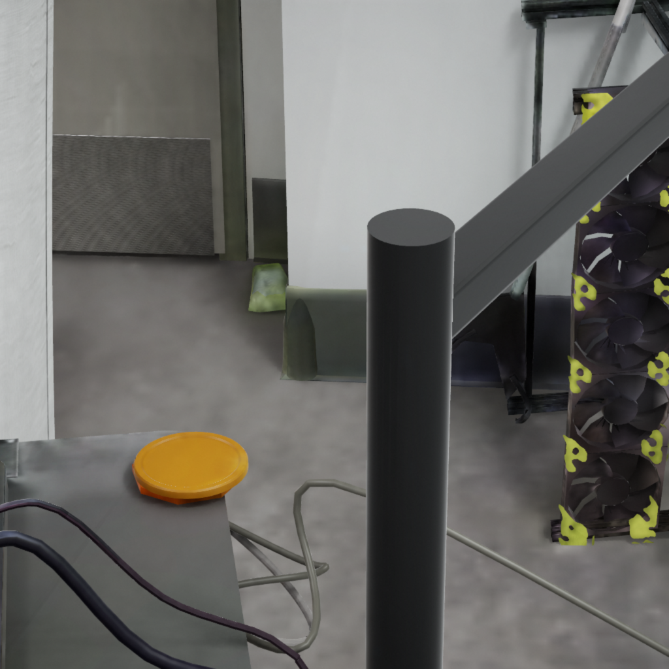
distance camera point [469, 528]
1: 10.28 m
2: 2.61 m
3: 20.40 m
4: 5.18 m
2

What's the length of the vector from point [511, 445] to point [519, 596]?
1: 0.77 m
2: 0.17 m
3: 1.64 m
4: 0.36 m
4

Less than 1.4 m between the lens and point [210, 268]?
1: Yes
2: No
2

Straight-line distance, the round orange lid at pixel [177, 457] to the green block at pixel [268, 284]?
1: 2.00 m
2: 3.02 m
3: 4.57 m
1

Pick the nearer of the green block at pixel [268, 284] and the round orange lid at pixel [177, 457].
1: the round orange lid
2: the green block
1

quick check: point [4, 54] or point [255, 374] closer to cam?
1: point [4, 54]
2: point [255, 374]
1

